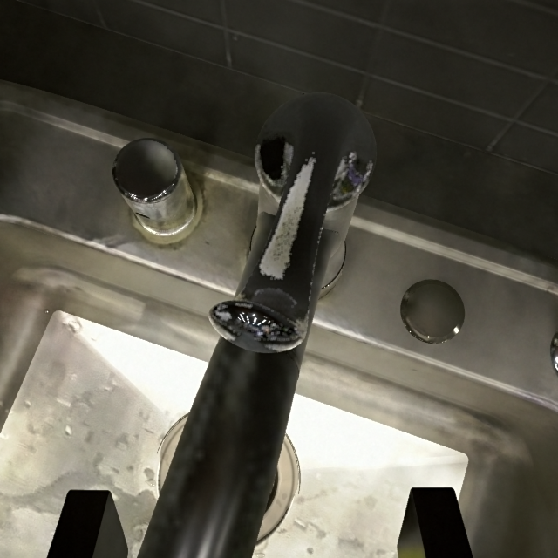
Q1. Determine if the end effector, advanced 10 cm along its pointing direction, would still be short of pixel [232, 35]. (yes/no)
A1. Yes

Q2. Camera distance of pixel [188, 245]? Round it. Reply in plain English.
A2. Looks like 40 cm.

Q3. Is pixel [427, 85] within 5 cm of the gripper's line of approach? (yes/no)
A3. No

